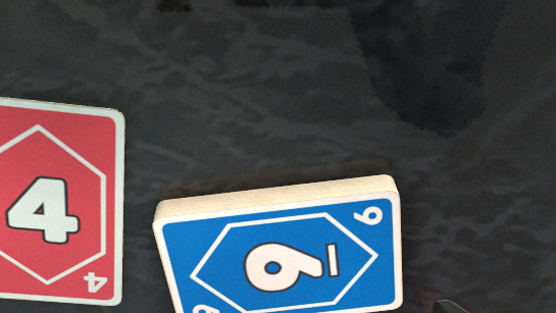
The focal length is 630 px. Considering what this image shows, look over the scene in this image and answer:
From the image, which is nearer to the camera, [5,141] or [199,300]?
[5,141]

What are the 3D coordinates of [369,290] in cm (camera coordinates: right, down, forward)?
(3.5, 5.1, 23.9)

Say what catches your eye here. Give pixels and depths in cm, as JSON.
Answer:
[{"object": "red card", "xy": [63, 176], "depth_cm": 22.0}]

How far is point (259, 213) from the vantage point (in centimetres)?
22.0

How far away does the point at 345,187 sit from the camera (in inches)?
8.72

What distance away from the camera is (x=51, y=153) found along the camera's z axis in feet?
0.706

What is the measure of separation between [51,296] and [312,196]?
11.1cm

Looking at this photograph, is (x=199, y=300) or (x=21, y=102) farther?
(x=199, y=300)

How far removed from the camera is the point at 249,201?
221mm

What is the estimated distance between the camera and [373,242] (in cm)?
22.8

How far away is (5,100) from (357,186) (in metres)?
0.120

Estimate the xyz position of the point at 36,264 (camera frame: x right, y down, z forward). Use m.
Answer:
(-0.091, 0.041, 0.239)

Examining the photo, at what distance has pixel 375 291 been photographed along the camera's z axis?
0.240m

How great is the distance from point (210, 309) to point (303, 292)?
0.119ft

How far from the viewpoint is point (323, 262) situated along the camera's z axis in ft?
0.760

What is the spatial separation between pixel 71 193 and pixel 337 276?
10.1 cm

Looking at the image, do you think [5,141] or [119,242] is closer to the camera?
[5,141]

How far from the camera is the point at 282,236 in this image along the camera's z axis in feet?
0.738
